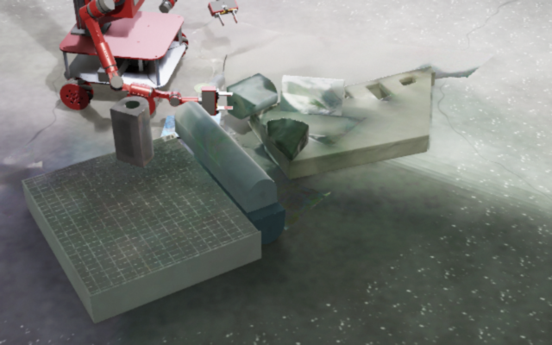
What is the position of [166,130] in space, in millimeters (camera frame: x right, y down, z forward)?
(-590, -226, 4784)

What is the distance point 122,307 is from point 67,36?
1.902 meters

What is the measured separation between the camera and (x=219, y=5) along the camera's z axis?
5157mm

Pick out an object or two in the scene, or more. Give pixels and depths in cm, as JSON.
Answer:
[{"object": "dark green wedge", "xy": [289, 134], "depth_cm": 446.7}, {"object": "long rounded block", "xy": [245, 179], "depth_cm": 397.4}, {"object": "grid-patterned slab", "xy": [101, 226], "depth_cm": 395.6}, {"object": "dark grey hollow block", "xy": [128, 142], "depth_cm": 423.5}, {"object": "grey-green block", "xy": [264, 97], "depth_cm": 468.6}]

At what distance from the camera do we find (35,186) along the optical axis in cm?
417.1

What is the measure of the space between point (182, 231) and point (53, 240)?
1.908ft

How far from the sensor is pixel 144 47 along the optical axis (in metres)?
4.877

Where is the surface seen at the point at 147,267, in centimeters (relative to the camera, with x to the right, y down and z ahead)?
(-53.9, 40.1, 372.6)

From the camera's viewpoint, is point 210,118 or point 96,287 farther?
point 210,118

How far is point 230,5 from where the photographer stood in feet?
16.973

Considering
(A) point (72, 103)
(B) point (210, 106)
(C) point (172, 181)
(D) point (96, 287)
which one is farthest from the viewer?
(A) point (72, 103)

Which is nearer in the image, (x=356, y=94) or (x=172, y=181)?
(x=172, y=181)

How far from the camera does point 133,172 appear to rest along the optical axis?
4.263m

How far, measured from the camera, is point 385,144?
14.921ft

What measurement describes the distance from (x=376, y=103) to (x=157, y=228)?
1534 millimetres

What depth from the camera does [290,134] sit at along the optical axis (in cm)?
446.2

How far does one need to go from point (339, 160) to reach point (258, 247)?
79.0 cm

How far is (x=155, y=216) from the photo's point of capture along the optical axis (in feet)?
13.119
